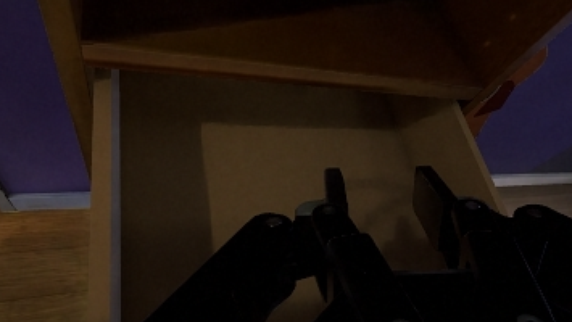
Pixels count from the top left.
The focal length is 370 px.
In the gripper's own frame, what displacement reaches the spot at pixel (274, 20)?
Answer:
left by 5.6 centimeters; up by 6.5 centimeters; forward by 17.5 centimeters
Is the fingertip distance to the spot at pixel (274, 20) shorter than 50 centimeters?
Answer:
yes
